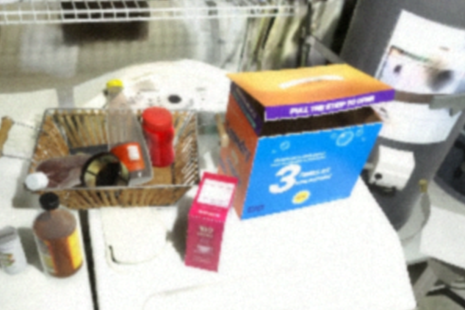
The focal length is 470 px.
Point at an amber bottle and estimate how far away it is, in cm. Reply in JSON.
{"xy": [55, 257], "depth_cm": 80.4}
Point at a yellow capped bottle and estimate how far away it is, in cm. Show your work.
Pixel: (135, 154)
Endpoints: (108, 84), (139, 184)
Size in the image = √((139 − 108)² + (184 − 84)²) = 105 px
Actual size ≈ 23.5 cm
Distance = focal length × actual size / size in the image = 470 × 23.5 / 105 = 105.2 cm
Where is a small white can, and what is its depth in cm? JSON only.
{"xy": [11, 249], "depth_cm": 80.4}
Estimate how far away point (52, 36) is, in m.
1.271
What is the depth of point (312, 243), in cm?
101.4
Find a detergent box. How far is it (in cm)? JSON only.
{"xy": [307, 111], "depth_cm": 84.7}
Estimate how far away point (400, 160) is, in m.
1.408
